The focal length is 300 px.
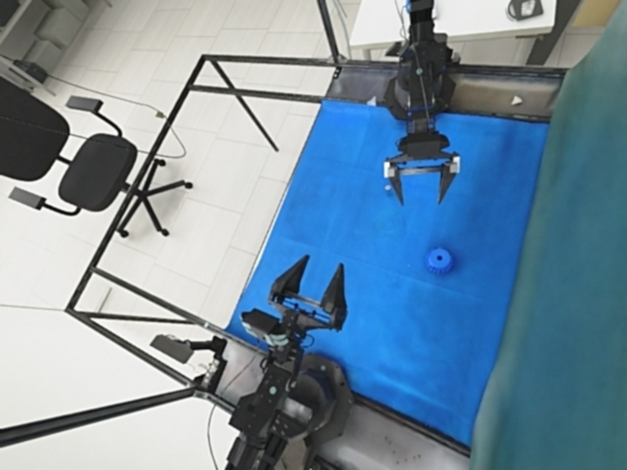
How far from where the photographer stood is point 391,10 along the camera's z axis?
1161 mm

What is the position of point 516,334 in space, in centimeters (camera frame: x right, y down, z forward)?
(45.6, 22.3, 68.0)

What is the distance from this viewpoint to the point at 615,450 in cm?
31.6

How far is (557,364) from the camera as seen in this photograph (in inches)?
19.26

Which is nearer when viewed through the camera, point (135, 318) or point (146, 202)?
point (135, 318)

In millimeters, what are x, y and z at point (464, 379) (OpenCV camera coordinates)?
(355, 341, 712)

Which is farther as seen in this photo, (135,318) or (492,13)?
(135,318)

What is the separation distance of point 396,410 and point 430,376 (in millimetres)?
118

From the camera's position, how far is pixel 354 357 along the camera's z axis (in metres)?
0.798

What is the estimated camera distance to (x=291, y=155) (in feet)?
6.507

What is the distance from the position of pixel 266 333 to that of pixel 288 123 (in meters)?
1.873

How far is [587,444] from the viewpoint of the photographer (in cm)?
36.1

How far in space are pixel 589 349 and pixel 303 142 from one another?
180.7 centimetres

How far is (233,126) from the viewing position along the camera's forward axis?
2.224 metres

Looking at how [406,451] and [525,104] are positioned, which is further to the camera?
[525,104]

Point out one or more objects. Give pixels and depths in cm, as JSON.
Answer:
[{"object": "blue gear", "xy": [443, 255], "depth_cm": 76.8}]

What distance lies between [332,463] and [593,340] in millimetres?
624

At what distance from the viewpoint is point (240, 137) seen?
2169 millimetres
